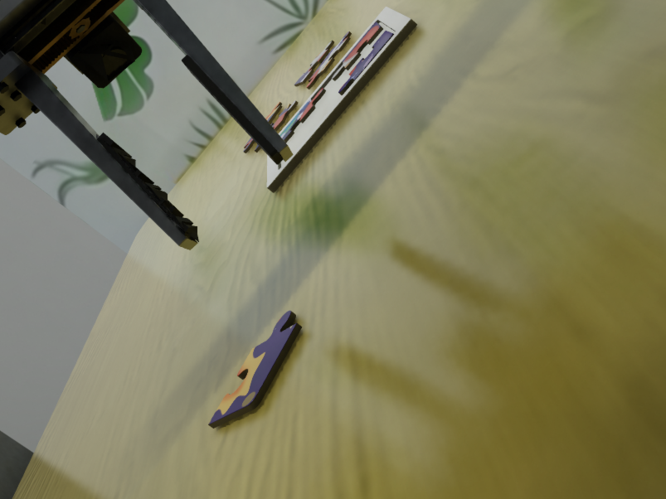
Query: distance from camera to pixel [379, 325]? Roughly is fine. Write numbers in words.
Result: Ten inches.
Query: What is the distance between the camera and pixel [402, 336]? Roughly is fine. Write numbers in words.
Result: Nine inches.
Query: Pixel [201, 245] is how far from pixel [402, 336]? Roughly is fine. Write numbers in words.
Result: Fifteen inches.
